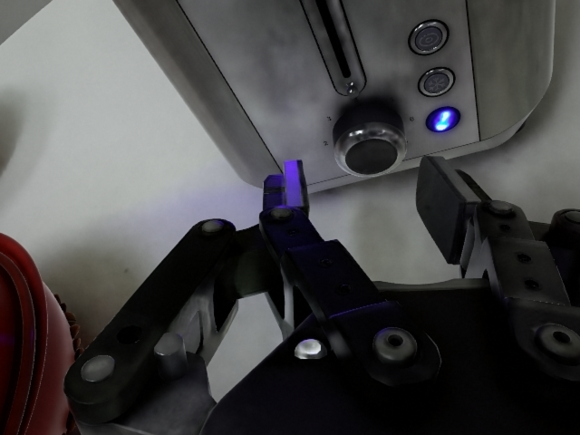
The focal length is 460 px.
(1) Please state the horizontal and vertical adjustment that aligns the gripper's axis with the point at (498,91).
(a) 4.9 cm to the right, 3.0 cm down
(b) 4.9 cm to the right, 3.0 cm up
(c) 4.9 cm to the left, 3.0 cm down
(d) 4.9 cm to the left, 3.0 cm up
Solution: (b) 4.9 cm to the right, 3.0 cm up
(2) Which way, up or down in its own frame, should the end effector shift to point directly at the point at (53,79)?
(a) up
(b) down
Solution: (b) down
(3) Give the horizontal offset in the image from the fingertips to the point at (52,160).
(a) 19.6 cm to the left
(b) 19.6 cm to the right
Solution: (a) 19.6 cm to the left
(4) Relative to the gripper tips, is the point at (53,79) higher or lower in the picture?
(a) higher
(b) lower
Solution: (a) higher
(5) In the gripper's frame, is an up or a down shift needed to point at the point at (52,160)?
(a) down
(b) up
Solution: (a) down
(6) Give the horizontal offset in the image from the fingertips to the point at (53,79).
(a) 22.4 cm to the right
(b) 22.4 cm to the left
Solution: (b) 22.4 cm to the left
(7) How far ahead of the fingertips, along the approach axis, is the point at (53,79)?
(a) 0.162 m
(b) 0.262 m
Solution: (b) 0.262 m
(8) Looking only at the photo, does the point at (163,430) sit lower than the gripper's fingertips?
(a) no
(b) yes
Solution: (b) yes
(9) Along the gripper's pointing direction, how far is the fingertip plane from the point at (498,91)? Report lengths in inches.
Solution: 0.4 in
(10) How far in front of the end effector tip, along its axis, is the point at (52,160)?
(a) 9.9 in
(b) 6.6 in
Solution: (b) 6.6 in
